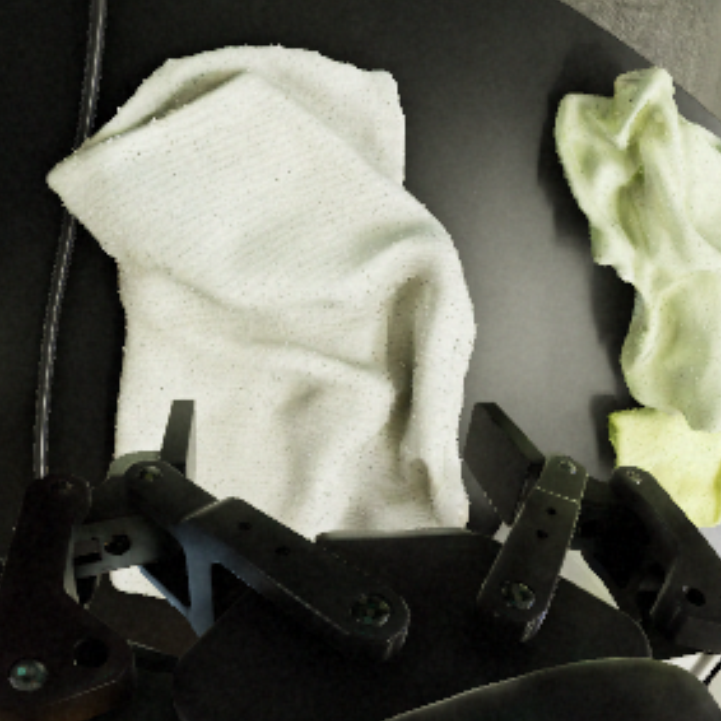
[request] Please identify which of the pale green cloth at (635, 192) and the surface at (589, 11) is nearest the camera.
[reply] pale green cloth at (635, 192)
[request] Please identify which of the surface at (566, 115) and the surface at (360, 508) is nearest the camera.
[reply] surface at (566, 115)
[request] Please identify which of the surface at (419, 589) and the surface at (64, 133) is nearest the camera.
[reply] surface at (419, 589)
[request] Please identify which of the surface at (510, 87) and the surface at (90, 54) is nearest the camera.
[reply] surface at (90, 54)
